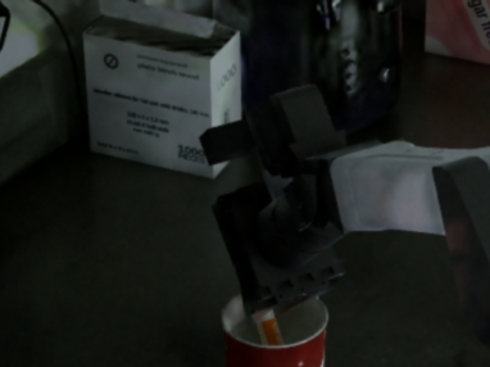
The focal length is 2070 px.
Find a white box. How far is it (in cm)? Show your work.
Position in the image: (162, 51)
Endpoints: (86, 71), (240, 105)
Size in pixels = √((240 - 86)² + (105 - 71)²) = 158 px
Physical size ≈ 16.3 cm
Distance = focal length · physical size / size in pixels = 2070 · 16.3 / 158 = 213.6 cm
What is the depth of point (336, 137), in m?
1.610
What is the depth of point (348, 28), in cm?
214.8
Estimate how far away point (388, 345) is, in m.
1.905
